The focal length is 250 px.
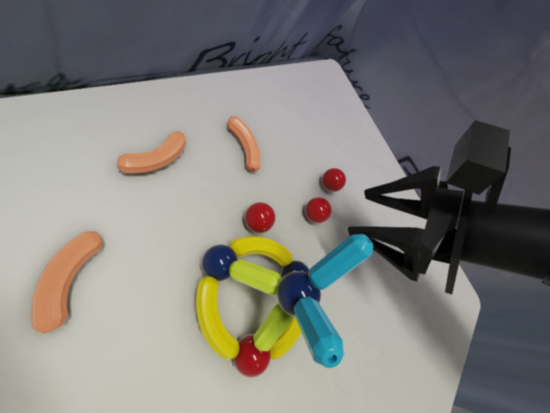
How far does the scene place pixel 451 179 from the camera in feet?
0.578

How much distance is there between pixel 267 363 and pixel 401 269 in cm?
15.8

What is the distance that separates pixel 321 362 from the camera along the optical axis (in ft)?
0.442

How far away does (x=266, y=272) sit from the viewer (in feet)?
0.713

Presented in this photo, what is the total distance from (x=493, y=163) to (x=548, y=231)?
82 mm

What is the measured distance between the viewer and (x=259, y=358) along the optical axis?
224 millimetres

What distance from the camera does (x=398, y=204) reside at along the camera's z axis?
292mm

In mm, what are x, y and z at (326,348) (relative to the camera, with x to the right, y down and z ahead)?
(27, 75, 134)

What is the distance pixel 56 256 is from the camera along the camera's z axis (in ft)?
0.616

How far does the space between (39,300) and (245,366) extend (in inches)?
6.40

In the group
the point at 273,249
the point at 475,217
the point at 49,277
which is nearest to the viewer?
the point at 49,277

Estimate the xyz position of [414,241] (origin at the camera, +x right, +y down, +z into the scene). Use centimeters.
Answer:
(11.7, 3.0, 21.3)

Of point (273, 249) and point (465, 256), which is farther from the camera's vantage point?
point (273, 249)

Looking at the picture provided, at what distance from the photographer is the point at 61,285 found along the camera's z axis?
184 mm

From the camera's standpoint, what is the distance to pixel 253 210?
276 mm

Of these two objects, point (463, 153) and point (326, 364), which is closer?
point (326, 364)
